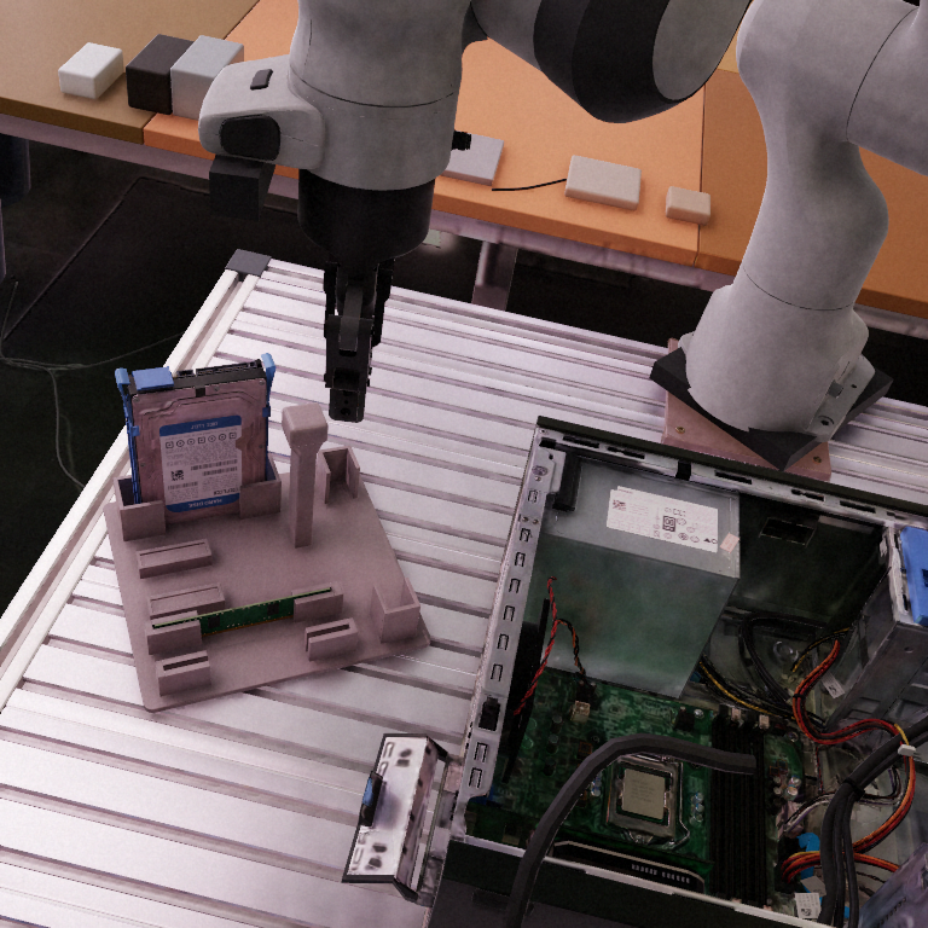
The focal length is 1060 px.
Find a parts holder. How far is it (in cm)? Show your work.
Pixel: (191, 574)
Edges: (118, 584), (380, 521)
Span in the image = sqrt((380 - 118)^2 + (584 - 521)^2) = 269 px
Physical span: about 22.1 cm
Distance from the camera = focal length * physical span / span in the image = 1060 * 22.1 / 269 = 87.1 cm
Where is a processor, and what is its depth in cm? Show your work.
Pixel: (645, 807)
Edges: (638, 819), (649, 774)
Span in the image = sqrt((649 - 638)^2 + (819 - 774)^2) = 46 px
Physical span: about 3.3 cm
Distance from the camera = focal length * physical span / span in the image = 1060 * 3.3 / 46 = 76.0 cm
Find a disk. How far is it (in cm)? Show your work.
Pixel: (206, 425)
Edges: (129, 448), (268, 433)
Span in the image = sqrt((268 - 129)^2 + (448 - 433)^2) = 140 px
Physical span: about 10.7 cm
Distance from the camera = focal length * physical span / span in the image = 1060 * 10.7 / 140 = 81.0 cm
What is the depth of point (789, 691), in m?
0.840
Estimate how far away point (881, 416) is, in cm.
113.6
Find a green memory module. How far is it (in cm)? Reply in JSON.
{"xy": [237, 618], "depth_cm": 80.9}
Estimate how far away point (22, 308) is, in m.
2.230
